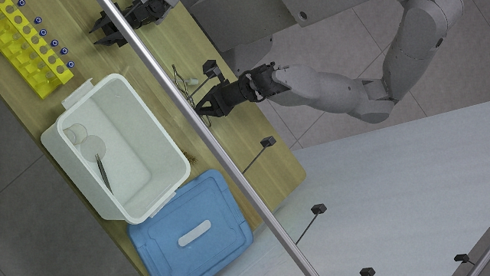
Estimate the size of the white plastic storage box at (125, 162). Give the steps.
Actual size ≈ 35.9 cm
Edges: (70, 94), (161, 207)
Apparent size = √((161 − 70)² + (207 − 94)²) = 145 px
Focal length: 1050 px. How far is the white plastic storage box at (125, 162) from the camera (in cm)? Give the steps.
Distance from the camera = focal length × actual size / apparent size = 1050 × 35.9 / 145 = 260.0 cm
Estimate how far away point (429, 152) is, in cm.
268.4
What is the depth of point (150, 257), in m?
2.774
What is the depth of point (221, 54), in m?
3.471
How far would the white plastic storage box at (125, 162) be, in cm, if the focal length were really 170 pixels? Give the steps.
Distance from the camera = focal length × actual size / apparent size = 170 × 35.9 / 145 = 42.1 cm
